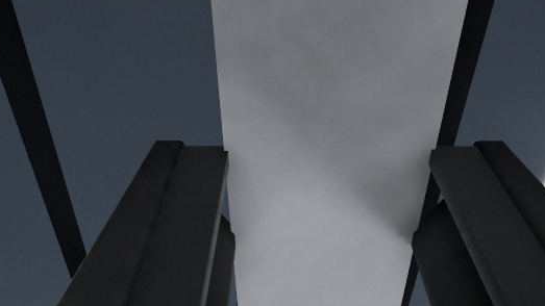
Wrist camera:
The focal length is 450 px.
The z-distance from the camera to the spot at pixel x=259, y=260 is 86 millimeters.
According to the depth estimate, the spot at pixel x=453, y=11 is 60 millimeters from the camera.
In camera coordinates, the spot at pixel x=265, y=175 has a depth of 75 millimeters.
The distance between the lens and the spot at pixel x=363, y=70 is 64 millimeters.
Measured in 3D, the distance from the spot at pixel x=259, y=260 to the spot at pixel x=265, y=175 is 20 millimeters.
